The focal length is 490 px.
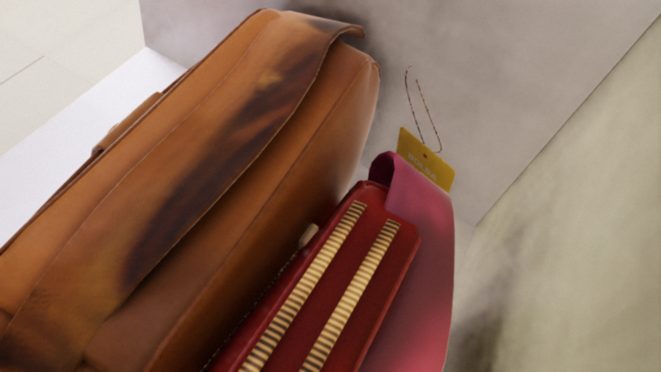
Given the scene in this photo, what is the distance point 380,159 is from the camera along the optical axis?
0.25 metres

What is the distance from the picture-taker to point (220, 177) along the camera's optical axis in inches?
7.53

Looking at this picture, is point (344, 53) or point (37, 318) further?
point (344, 53)

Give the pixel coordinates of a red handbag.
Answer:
[392, 254]

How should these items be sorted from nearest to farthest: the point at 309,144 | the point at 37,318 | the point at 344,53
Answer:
1. the point at 37,318
2. the point at 309,144
3. the point at 344,53

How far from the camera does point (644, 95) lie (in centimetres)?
19.4

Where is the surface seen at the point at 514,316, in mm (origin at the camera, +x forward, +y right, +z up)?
(203, 76, -54)

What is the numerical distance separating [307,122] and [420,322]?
0.11m

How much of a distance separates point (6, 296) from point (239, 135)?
103mm

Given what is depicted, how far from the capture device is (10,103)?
1.29 metres

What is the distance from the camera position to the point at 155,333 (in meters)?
0.17

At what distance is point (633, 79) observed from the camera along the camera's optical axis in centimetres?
21.6

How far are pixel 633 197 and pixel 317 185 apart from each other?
0.14 meters

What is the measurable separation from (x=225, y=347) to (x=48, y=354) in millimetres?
62

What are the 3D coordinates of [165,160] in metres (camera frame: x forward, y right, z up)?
(0.202, -0.068, 0.011)

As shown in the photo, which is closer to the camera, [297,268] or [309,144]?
[297,268]

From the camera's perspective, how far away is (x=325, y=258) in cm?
18.6

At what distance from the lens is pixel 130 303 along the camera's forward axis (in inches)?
6.84
